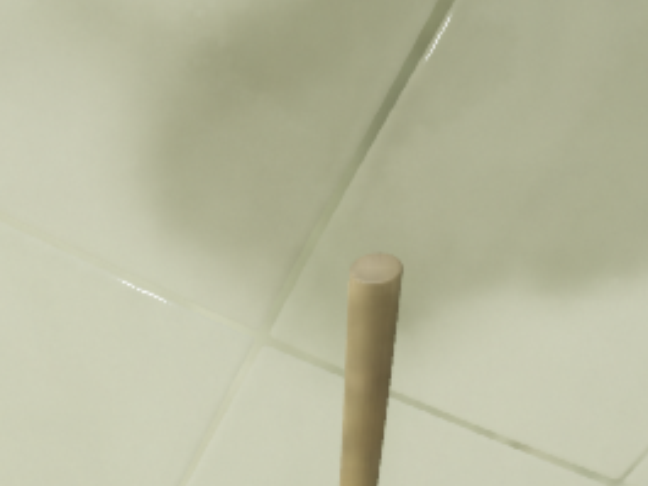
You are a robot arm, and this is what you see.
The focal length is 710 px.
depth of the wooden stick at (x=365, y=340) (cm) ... 5.1
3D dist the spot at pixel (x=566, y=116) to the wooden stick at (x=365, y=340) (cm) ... 10.7
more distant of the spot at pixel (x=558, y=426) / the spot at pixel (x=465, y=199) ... spot at pixel (x=558, y=426)
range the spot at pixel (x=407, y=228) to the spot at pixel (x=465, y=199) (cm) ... 1.4
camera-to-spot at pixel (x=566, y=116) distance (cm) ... 14.1
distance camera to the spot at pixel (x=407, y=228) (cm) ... 15.4
